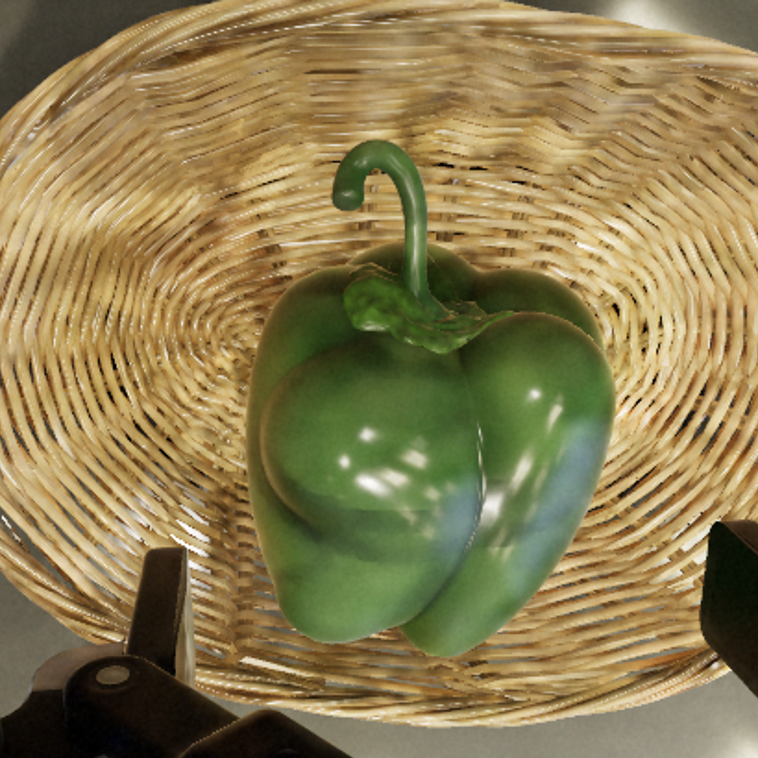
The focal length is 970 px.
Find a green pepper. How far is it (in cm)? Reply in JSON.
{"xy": [392, 477], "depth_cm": 18.0}
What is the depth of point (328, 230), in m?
0.248
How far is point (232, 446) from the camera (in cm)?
26.2
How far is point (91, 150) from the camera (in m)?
0.201
